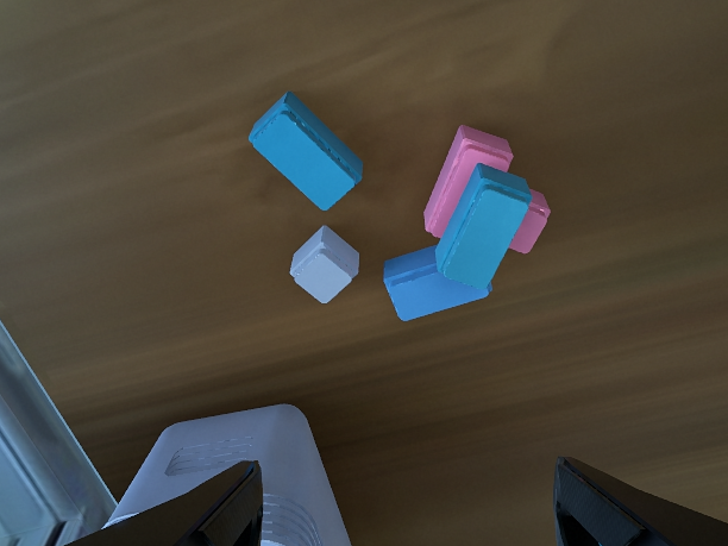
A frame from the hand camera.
(1) Please tell me the depth of the turquoise toy block at pixel [484, 218] as seen from the camera.
Solution: 10.7 inches
(2) Tell me how far into the scene the white toy block at pixel [317, 275] sits, measured from the camera.
Solution: 12.1 inches
(3) Along the viewing direction, how far away is the pink toy block at pixel [484, 148]?
Solution: 11.2 inches
(4) Quick one: depth of the spot at pixel [510, 189]?
Solution: 10.7 inches
(5) How far into the scene is the spot at pixel [725, 545], counting from the camera?
Solution: 4.7 inches
(6) From where the camera sits, does the spot at pixel [320, 484] lie nearer than the spot at pixel [650, 522]?
Solution: No
